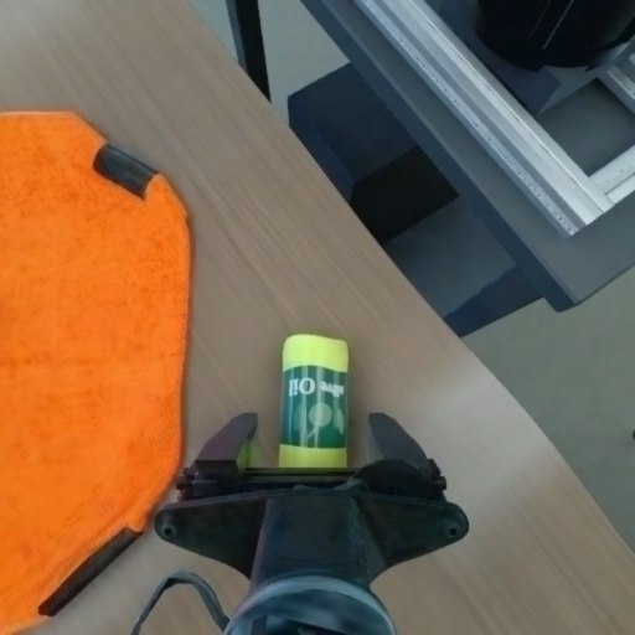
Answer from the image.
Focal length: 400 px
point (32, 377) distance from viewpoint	217 mm
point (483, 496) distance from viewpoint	208 mm
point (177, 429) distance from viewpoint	210 mm
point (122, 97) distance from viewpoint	262 mm
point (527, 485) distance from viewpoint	210 mm
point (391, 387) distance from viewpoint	220 mm
